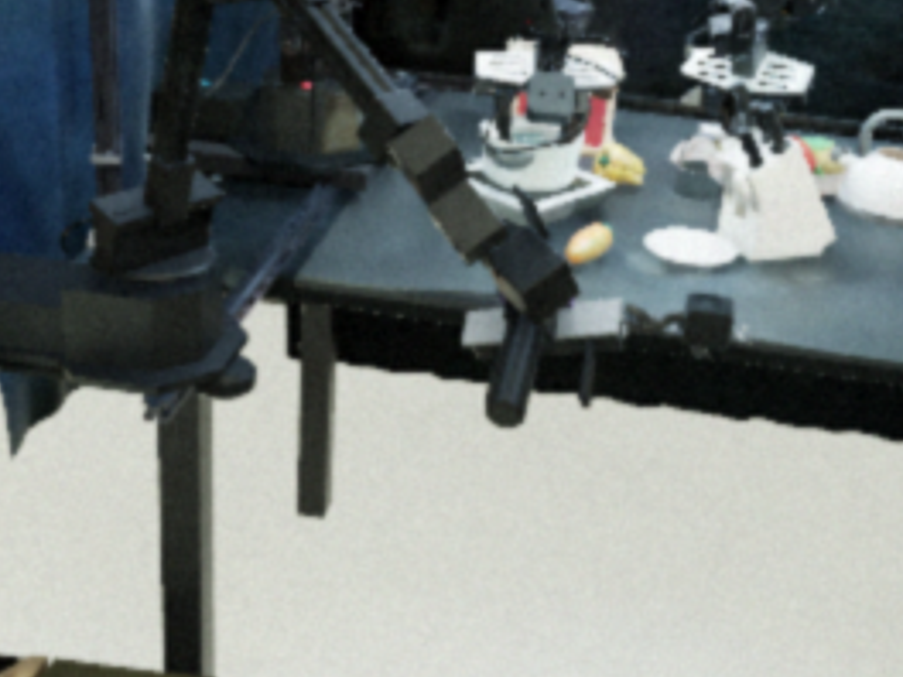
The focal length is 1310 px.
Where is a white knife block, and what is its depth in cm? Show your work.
Position in the image: (791, 182)
Opposite edges: (766, 144), (779, 259)
Size in the image = √((779 - 766)² + (259 - 144)²) = 116 px
True size ≈ 12.6 cm
Distance from the camera = focal length × true size / size in the image = 1310 × 12.6 / 116 = 142.3 cm
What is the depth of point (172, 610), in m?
1.570
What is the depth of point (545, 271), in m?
0.828
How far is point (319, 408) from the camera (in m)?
2.144
